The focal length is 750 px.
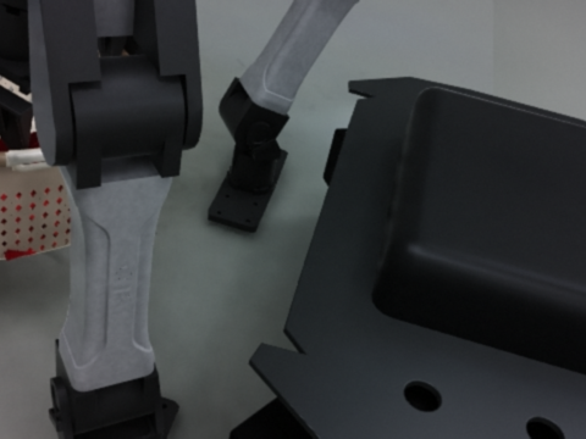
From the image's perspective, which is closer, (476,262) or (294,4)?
(476,262)

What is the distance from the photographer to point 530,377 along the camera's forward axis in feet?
1.90

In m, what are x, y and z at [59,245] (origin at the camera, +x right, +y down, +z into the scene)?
(-0.240, 0.027, 0.765)

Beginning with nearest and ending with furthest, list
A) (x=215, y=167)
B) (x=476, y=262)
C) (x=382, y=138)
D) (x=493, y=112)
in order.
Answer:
(x=476, y=262)
(x=493, y=112)
(x=382, y=138)
(x=215, y=167)

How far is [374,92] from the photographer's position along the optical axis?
2.953 ft

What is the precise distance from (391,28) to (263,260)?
0.85m

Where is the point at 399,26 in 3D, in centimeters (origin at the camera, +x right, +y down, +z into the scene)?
(23.3, -42.3, 164.8)

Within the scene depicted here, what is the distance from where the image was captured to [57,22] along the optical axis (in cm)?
40.5

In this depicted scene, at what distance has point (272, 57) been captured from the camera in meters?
0.93

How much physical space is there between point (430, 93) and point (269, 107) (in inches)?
9.73

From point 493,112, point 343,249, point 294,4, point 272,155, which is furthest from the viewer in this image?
point 272,155

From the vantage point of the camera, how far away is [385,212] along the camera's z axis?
0.71m

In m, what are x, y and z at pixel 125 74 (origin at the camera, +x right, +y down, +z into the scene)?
(-0.098, -0.085, 0.438)

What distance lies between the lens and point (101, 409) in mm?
588

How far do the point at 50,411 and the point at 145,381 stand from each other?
0.09 m

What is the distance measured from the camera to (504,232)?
0.60 metres

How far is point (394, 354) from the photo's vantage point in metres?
0.57

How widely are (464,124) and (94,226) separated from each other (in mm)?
399

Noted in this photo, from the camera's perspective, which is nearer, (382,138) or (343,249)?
(343,249)

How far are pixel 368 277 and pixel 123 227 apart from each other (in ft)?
0.76

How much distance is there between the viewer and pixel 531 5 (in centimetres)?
191.2

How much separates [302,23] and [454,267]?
1.469 ft

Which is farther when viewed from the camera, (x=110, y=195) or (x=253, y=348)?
(x=253, y=348)
